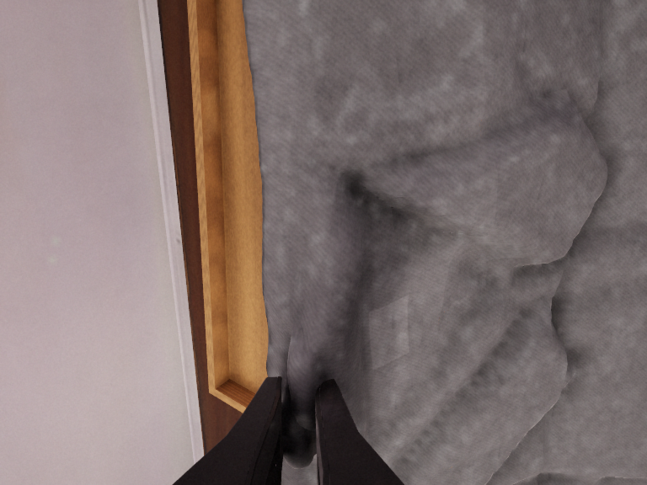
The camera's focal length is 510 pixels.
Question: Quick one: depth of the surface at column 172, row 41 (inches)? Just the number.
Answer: 14.6

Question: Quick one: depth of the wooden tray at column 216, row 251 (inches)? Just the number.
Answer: 15.2

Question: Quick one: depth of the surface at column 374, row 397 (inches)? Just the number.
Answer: 7.3

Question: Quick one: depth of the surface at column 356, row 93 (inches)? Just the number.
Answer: 4.9

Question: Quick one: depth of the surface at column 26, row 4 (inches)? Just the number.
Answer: 13.2

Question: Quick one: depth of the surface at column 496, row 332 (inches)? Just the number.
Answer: 7.6

